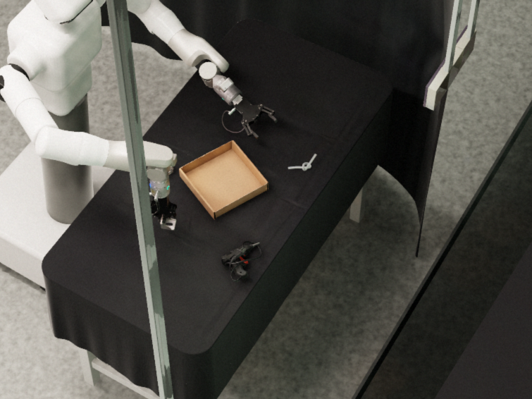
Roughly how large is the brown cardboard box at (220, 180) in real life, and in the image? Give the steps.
Real span: about 20.9 cm
Edges: (194, 195), (252, 163)
Span in the image = sqrt((252 - 194)^2 + (195 - 163)^2) = 66 px
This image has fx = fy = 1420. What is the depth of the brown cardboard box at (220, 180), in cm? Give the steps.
Distance from the camera = focal length * real span / span in the image = 1420 * 20.9 / 66 = 449.7 cm
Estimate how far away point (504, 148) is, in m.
5.288
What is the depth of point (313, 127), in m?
4.551
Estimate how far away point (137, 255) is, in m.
4.301
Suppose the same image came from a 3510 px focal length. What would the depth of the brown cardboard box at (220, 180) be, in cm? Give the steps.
Distance from the camera = focal length * real span / span in the image = 3510 * 20.9 / 66 = 1111.5 cm
